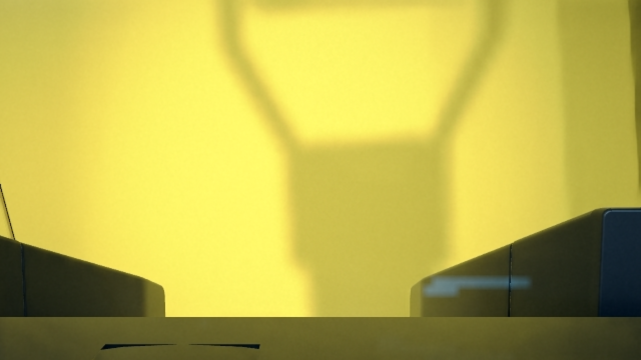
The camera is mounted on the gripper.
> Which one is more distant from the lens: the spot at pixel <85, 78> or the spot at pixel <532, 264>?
The spot at pixel <85, 78>.
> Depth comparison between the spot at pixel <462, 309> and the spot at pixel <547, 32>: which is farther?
The spot at pixel <547, 32>.
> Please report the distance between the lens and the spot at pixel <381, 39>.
Approximately 0.256 m.
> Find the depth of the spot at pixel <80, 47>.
Approximately 0.270 m.
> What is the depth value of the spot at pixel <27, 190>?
Approximately 0.283 m.
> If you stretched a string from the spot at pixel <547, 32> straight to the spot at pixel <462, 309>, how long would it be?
Approximately 0.176 m.
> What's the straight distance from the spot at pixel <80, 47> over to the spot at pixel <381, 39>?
Approximately 0.111 m.
